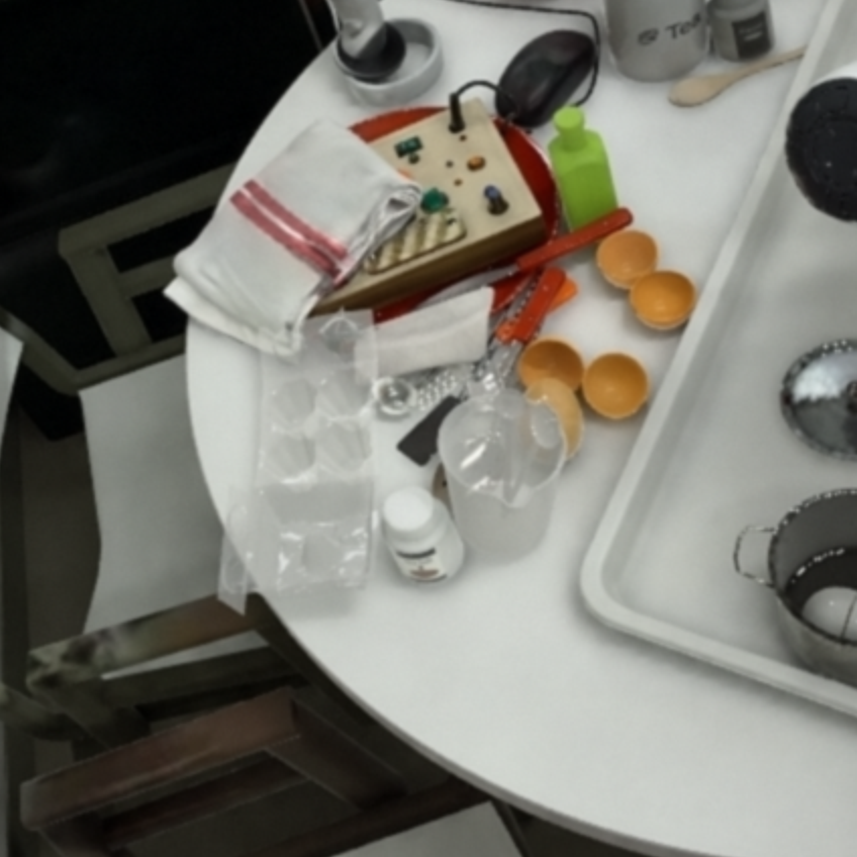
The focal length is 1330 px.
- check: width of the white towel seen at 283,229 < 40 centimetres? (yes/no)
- Yes
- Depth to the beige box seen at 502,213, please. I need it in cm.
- 101.4 centimetres
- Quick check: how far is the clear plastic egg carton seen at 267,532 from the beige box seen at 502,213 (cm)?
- 30.1 centimetres
